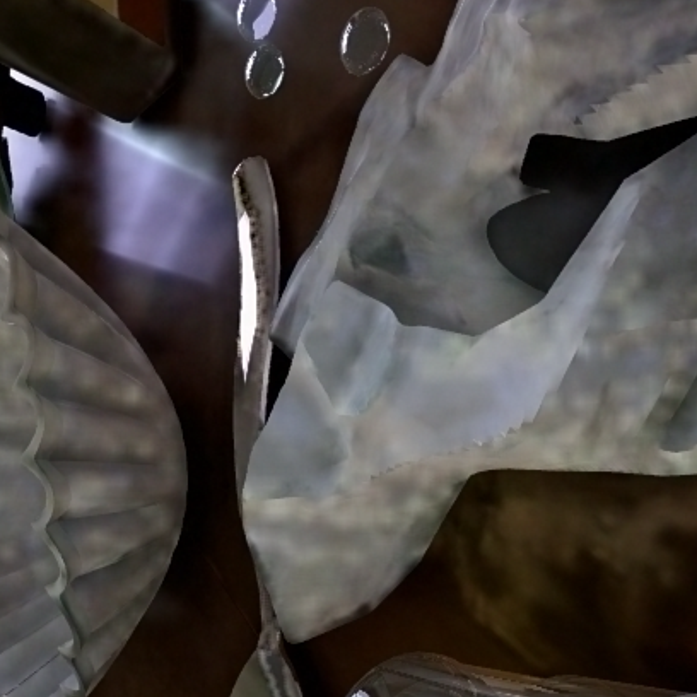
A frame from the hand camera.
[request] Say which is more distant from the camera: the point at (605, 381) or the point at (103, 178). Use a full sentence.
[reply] Of the point at (605, 381) and the point at (103, 178), the more remote from the camera is the point at (103, 178).
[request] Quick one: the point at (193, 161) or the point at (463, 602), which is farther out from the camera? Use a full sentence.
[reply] Between the point at (193, 161) and the point at (463, 602), the one that lies farther from the camera is the point at (193, 161).
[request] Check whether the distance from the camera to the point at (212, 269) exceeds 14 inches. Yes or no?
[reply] No.
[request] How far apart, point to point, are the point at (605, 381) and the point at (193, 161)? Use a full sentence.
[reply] As the crow flies, the point at (605, 381) to the point at (193, 161) is 7.4 inches.
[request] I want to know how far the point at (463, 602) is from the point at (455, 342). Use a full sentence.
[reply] Measured in 3D, the distance from the point at (463, 602) to the point at (455, 342) is 2.5 inches.
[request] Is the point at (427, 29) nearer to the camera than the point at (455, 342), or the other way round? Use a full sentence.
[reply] Of the point at (455, 342) and the point at (427, 29), the lower depth value goes to the point at (455, 342).
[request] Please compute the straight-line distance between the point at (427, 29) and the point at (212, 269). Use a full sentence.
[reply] The point at (212, 269) lies at a distance from the point at (427, 29) of about 3.9 inches.
